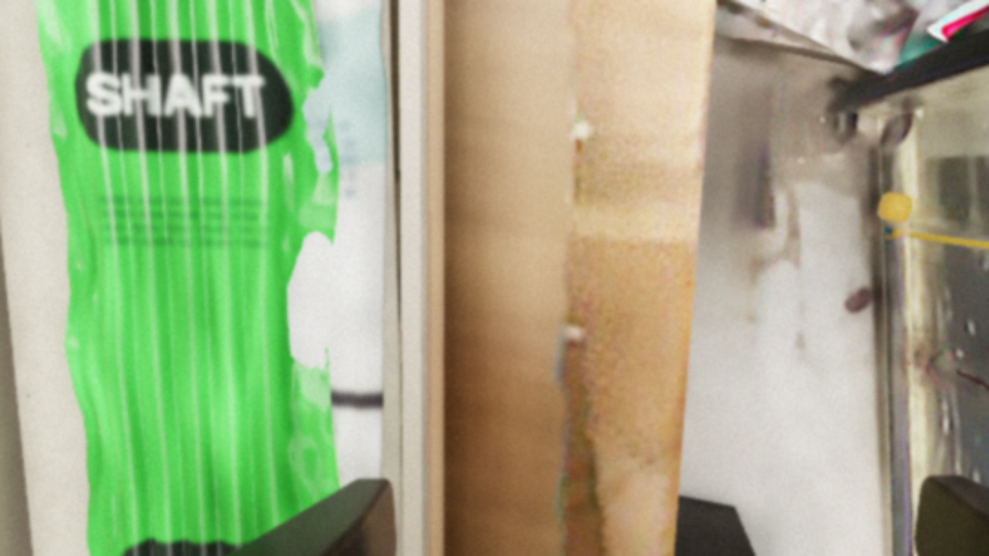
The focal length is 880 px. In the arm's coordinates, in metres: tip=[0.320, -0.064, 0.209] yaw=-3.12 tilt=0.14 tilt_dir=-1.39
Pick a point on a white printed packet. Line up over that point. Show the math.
White printed packet: at (320, 282)
Spot straight below the gripper: (615, 302)
Gap right in the image ≈ -0.071 m
Gap up in the image ≈ 0.017 m
Image right, in the arm's axes = (cos(yaw), sin(yaw)) = (cos(-3.12), sin(-3.12)) = (-1.000, -0.022)
Image up, in the arm's axes = (-sin(yaw), cos(yaw)) = (0.022, -1.000)
Move = gap right × image right + gap up × image up = -0.071 × (-1.000, -0.022) + 0.017 × (0.022, -1.000) = (0.071, -0.015) m
Goal = tip + move = (0.320, -0.064) + (0.071, -0.015) = (0.391, -0.079) m
Distance to move = √(0.071² + (-0.015)²) = 0.073 m
Lined up before the move (within 0.02 m)? 0.073 ≥ 0.02, so no
